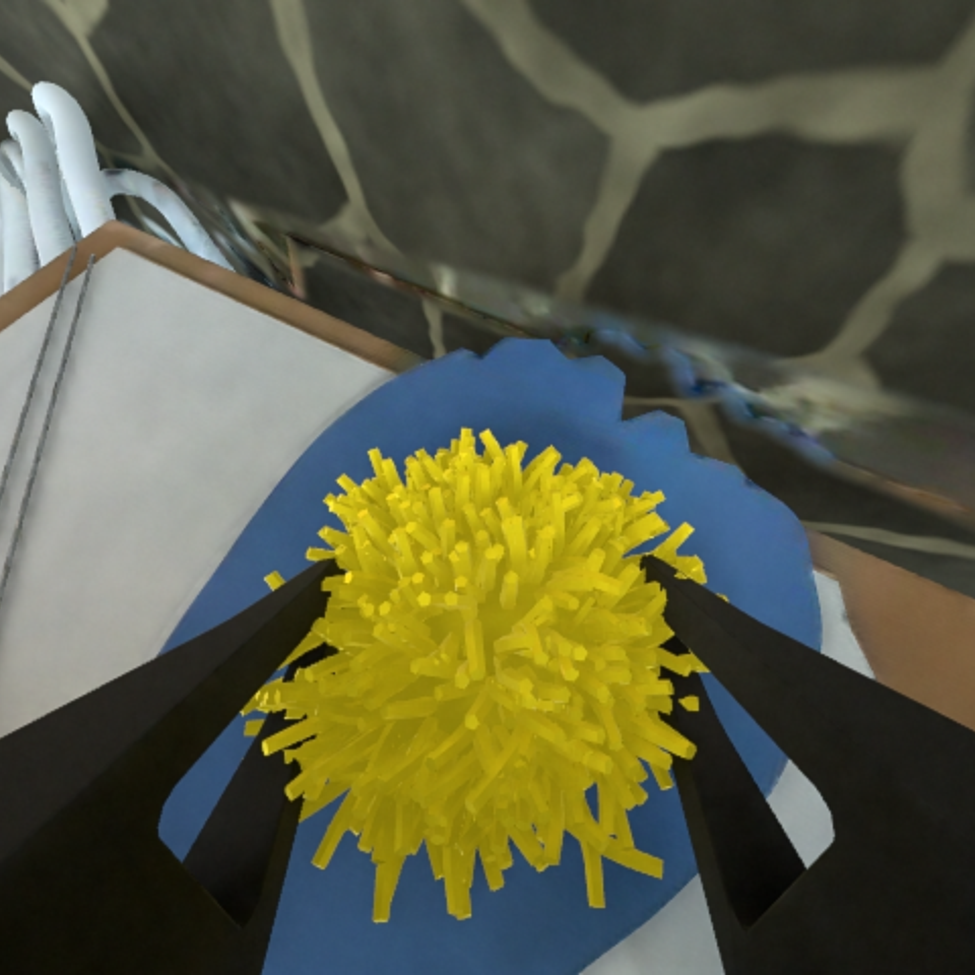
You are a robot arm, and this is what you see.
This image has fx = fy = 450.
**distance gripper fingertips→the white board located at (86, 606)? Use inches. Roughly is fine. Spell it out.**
Six inches

